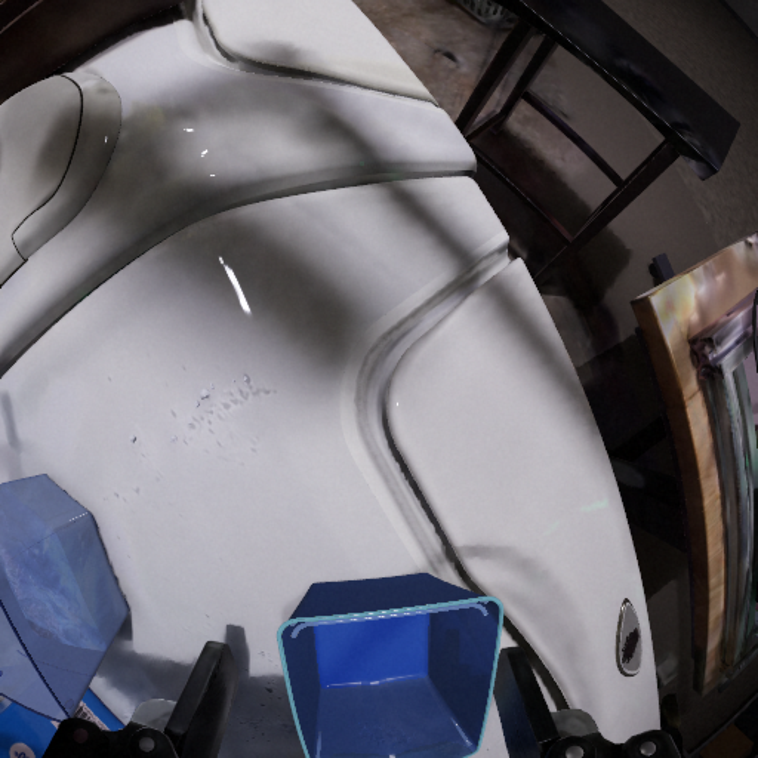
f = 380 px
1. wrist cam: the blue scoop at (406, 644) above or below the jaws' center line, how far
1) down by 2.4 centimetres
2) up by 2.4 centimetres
1
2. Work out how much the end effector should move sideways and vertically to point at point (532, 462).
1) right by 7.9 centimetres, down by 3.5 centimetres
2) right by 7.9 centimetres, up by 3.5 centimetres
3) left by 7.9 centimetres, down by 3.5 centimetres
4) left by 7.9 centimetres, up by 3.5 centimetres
2
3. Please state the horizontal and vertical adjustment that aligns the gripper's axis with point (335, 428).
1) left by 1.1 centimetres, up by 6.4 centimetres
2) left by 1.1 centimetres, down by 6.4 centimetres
1
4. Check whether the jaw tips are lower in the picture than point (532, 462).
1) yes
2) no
1
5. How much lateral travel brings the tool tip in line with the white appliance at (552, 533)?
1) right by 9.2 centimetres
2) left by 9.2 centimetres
1
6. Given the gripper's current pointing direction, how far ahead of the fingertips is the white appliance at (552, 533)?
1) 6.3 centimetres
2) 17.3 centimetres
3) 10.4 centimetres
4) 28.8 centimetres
1
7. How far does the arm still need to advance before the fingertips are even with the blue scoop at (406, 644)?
2.0 centimetres
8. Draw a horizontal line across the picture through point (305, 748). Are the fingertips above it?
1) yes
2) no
1
